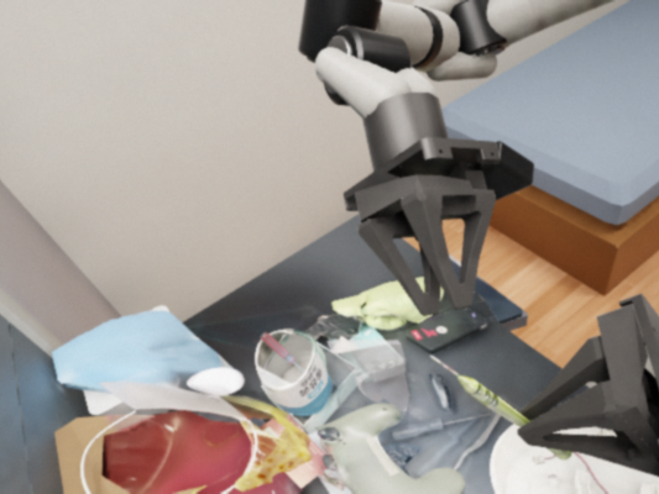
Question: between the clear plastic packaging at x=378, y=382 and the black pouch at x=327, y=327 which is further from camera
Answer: the black pouch

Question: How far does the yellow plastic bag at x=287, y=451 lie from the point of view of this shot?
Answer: around 0.578 metres

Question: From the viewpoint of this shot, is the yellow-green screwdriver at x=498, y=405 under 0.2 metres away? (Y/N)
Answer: N

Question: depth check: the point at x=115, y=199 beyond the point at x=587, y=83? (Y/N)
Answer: N

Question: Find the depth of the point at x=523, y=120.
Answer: around 1.739 metres

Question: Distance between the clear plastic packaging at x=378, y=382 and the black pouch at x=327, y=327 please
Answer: around 0.153 metres

